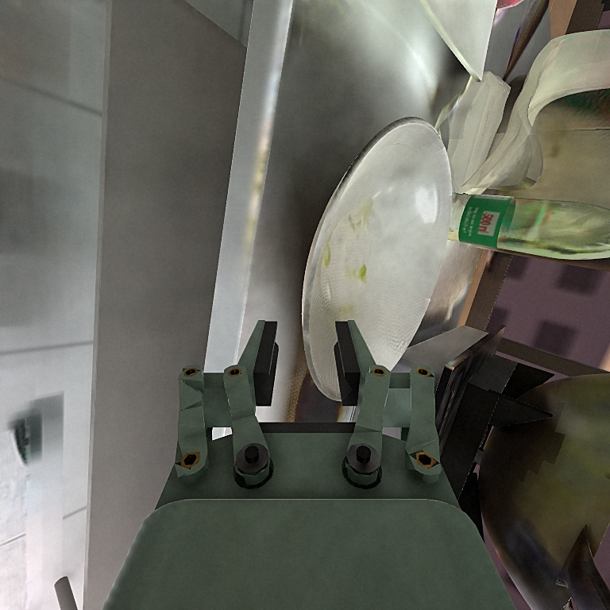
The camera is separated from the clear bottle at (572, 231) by 12.0 inches.
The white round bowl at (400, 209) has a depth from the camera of 12.2 inches.
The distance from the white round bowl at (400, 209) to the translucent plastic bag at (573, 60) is 10.3 inches.
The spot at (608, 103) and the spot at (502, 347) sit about 29.3 inches from each other.
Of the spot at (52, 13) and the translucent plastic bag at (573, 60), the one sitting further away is the spot at (52, 13).
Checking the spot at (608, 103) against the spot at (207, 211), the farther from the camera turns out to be the spot at (207, 211).
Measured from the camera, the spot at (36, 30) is 24.2 inches away.
